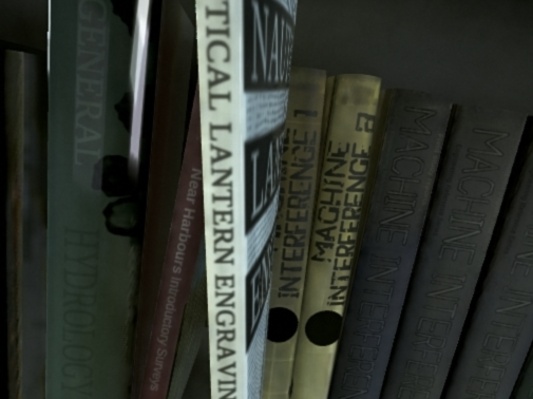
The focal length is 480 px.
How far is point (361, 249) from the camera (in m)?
0.297
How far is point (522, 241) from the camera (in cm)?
28.4
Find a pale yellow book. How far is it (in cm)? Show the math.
Position in the image: (340, 148)
Edges: (306, 262), (351, 269)
Size in the image = sqrt((351 - 306)^2 + (269 - 262)^2) = 46 px
Real size: about 2.9 cm
Distance from the camera = focal length * real size / size in the image = 480 * 2.9 / 46 = 30.3 cm
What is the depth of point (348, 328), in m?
0.313
